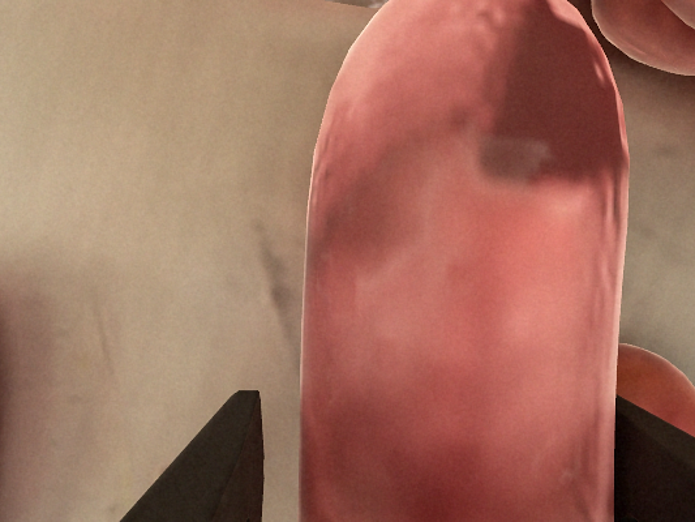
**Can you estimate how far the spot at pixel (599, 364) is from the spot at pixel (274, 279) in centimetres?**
10.0 centimetres

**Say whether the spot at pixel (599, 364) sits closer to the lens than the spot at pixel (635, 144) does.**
yes

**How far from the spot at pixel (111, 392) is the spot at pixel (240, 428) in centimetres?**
10.7 centimetres

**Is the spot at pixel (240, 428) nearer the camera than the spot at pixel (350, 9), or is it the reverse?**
the spot at pixel (240, 428)

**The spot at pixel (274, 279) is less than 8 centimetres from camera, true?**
no

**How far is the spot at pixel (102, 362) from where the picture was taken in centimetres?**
15.6 centimetres

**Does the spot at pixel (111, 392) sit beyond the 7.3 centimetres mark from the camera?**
yes

